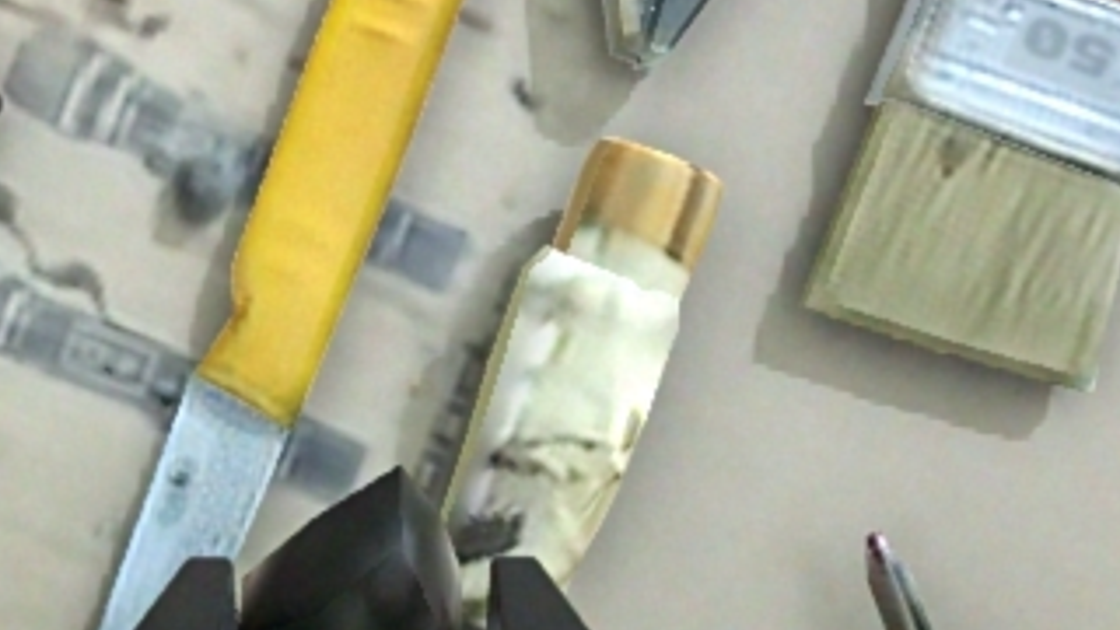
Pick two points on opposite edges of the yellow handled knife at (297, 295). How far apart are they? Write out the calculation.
Physical size ≈ 2.2 cm
Edge pixels: (231, 270), (342, 312)
Size in the image = sqrt((342 - 231)^2 + (312 - 270)^2) = 119 px
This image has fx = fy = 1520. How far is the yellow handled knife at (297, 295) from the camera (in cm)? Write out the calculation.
Depth = focal length * physical size / size in the image = 1520 * 2.2 / 119 = 28.1 cm
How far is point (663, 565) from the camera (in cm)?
29.1
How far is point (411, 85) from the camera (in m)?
0.281
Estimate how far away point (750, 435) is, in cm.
29.2
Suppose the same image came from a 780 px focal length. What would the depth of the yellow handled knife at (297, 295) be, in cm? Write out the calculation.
Depth = focal length * physical size / size in the image = 780 * 2.2 / 119 = 14.4 cm
